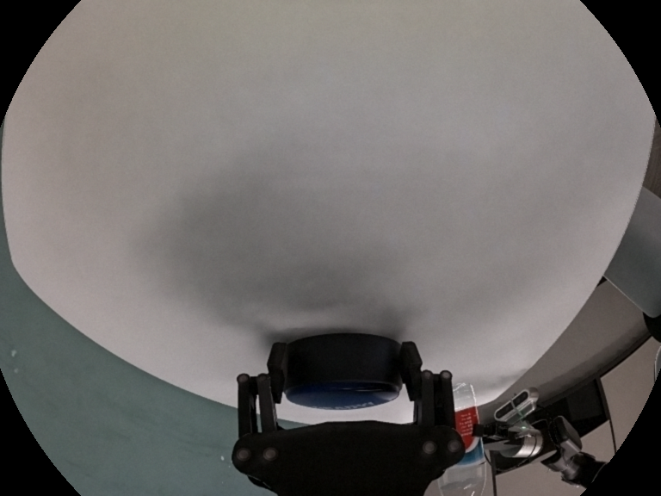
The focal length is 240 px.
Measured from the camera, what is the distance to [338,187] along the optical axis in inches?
2.71

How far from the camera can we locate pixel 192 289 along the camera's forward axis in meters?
0.11

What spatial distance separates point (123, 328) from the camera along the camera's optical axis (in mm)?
158

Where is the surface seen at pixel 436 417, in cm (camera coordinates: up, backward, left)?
(-8.5, -9.3, -5.3)

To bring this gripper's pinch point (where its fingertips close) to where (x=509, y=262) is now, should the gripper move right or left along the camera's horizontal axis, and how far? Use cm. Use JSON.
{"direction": "right", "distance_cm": 7.6}

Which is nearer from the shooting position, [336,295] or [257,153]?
[257,153]

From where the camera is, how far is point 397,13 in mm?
35

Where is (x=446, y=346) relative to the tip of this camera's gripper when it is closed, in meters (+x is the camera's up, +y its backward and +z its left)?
(-0.011, -0.028, -0.079)

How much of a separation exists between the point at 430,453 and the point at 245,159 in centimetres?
11.9

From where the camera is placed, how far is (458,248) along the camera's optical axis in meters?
0.09

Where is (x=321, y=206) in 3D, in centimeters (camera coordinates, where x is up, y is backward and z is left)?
(1.3, -7.3, 0.3)

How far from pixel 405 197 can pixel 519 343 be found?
228 millimetres

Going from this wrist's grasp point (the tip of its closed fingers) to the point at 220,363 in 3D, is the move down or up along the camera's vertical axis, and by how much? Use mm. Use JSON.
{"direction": "down", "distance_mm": 42}

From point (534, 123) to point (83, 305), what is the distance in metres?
0.32

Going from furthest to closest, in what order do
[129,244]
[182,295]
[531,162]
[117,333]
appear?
[117,333]
[182,295]
[129,244]
[531,162]

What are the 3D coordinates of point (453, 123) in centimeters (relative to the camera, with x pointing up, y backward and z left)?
(3.3, -5.4, -3.3)

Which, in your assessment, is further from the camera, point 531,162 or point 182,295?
point 182,295

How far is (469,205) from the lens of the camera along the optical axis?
7.2 cm

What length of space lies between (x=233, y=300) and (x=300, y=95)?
9.6cm

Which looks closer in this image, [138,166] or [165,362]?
[138,166]

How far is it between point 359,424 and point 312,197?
8.8 centimetres

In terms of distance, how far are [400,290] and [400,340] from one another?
58 mm

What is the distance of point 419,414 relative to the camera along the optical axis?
0.09 m

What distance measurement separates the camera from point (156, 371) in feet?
0.87

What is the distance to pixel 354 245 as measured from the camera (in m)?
0.09

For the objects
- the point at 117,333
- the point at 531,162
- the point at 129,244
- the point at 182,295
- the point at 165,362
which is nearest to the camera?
the point at 531,162

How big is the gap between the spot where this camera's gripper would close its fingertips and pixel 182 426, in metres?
0.41
